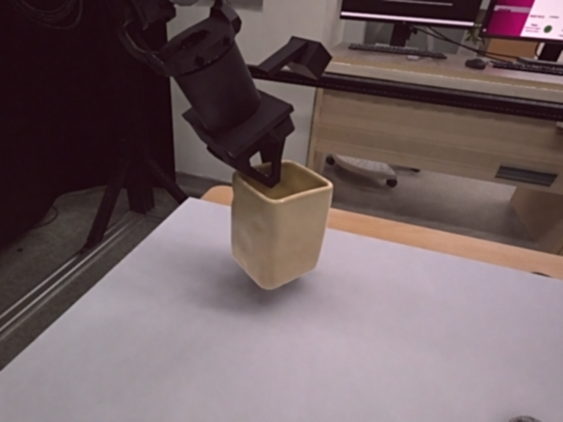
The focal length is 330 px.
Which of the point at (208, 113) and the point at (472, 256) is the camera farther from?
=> point at (472, 256)
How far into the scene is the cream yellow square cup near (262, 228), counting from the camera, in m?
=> 0.299
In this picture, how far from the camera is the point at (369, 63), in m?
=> 1.298
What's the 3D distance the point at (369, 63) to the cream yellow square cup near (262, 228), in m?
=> 1.221
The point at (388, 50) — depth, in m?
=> 1.485
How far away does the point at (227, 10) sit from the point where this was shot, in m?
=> 0.246
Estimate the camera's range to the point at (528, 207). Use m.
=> 1.751
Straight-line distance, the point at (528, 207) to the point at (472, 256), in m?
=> 1.614
